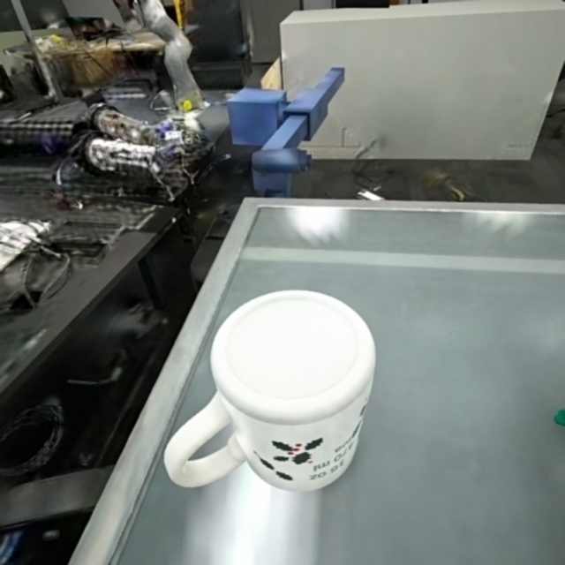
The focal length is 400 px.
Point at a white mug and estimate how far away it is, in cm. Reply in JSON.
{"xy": [295, 437], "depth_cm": 21.3}
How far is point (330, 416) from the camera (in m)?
0.207
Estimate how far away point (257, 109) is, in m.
1.624
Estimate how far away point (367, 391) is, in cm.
22.6
